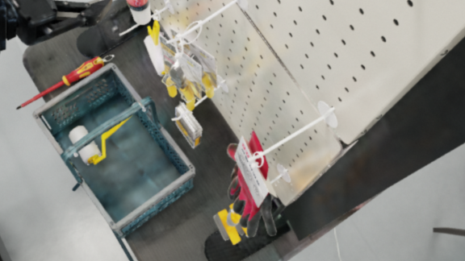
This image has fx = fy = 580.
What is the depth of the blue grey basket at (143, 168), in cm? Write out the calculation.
Actual span ~ 32.8 cm
Edges: (76, 83), (162, 210)
Apparent span = sqrt((162 - 76)**2 + (210 - 83)**2) = 153 px
Distance from the camera = focal length * actual span / apparent span = 580 * 32.8 / 153 = 124.3 cm
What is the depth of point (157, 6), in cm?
108.6
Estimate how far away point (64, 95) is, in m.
1.20
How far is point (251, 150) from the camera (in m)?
0.71
